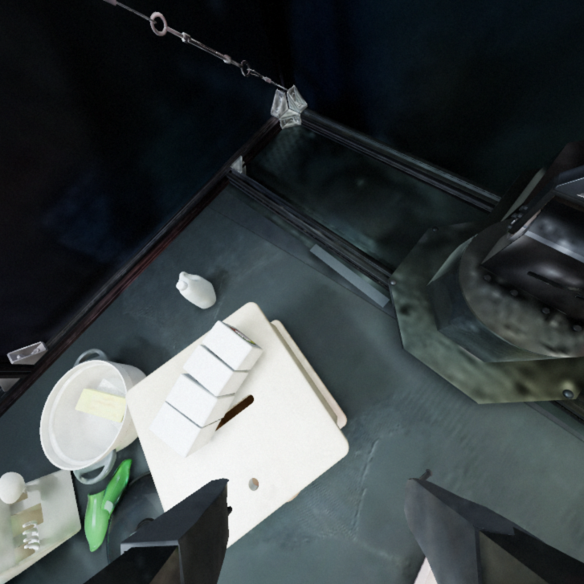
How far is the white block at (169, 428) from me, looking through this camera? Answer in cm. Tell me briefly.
Maybe 17.9 cm.
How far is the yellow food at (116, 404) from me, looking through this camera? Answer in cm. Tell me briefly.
Maybe 30.5 cm.
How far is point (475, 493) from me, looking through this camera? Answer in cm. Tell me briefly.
Maybe 25.1 cm.
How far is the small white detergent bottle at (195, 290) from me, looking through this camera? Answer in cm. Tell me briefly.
Maybe 32.0 cm.
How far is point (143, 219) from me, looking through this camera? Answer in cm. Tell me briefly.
Maybe 37.9 cm.
